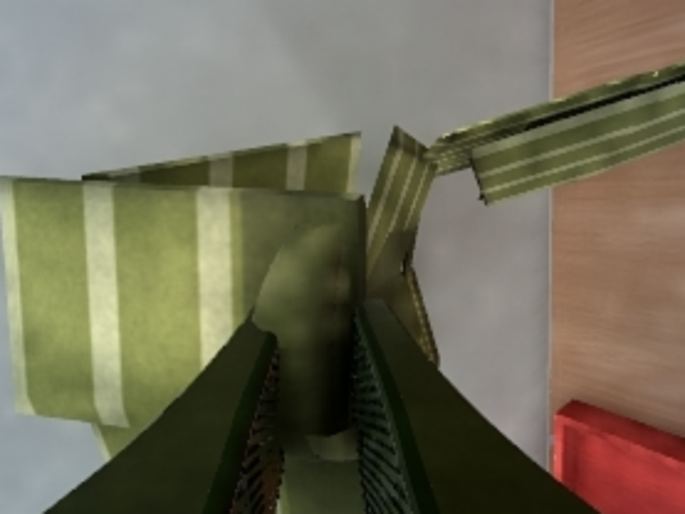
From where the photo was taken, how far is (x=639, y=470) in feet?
1.436

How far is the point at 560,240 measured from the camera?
45.6 centimetres

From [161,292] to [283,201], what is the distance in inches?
1.32

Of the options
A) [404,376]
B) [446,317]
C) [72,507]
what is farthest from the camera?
[446,317]

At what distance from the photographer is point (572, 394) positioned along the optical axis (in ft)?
1.569

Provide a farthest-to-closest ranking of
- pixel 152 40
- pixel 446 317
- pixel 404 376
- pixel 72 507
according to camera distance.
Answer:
pixel 446 317 > pixel 152 40 > pixel 404 376 > pixel 72 507

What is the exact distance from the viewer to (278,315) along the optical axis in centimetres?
6.9

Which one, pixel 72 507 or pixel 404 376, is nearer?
pixel 72 507

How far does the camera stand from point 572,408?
0.459 m

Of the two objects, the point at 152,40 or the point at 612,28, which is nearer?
the point at 152,40

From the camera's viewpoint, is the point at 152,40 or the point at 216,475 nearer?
the point at 216,475

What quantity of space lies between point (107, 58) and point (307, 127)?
0.112 meters

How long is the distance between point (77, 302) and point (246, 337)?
0.054 metres

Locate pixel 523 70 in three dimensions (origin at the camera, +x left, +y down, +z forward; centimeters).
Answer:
(-16.1, -17.0, 40.3)

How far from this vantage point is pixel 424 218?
1.111ft

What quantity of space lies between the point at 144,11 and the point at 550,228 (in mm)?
411

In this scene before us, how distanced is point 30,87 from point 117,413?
15.2 centimetres

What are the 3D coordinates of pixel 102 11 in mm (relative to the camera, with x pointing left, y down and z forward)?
(108, -110, 187)

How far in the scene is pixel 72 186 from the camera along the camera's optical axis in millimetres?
93

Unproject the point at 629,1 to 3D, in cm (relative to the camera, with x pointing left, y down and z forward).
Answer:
(-23.6, -21.3, 37.3)

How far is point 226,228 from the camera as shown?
88 millimetres

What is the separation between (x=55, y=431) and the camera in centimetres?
19.4

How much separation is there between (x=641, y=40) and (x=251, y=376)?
45.2cm
